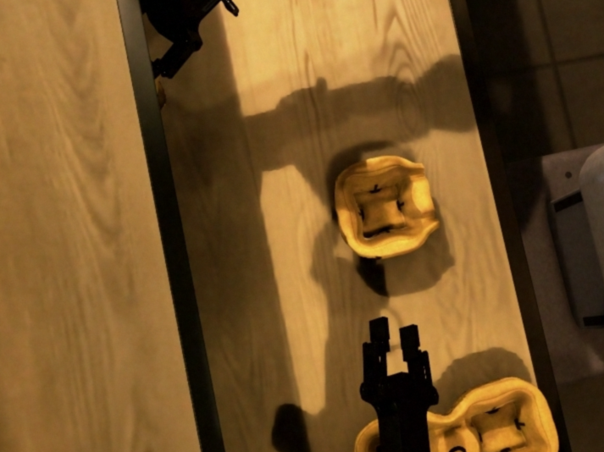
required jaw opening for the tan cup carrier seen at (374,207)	11.1 cm
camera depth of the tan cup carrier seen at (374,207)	116.9 cm
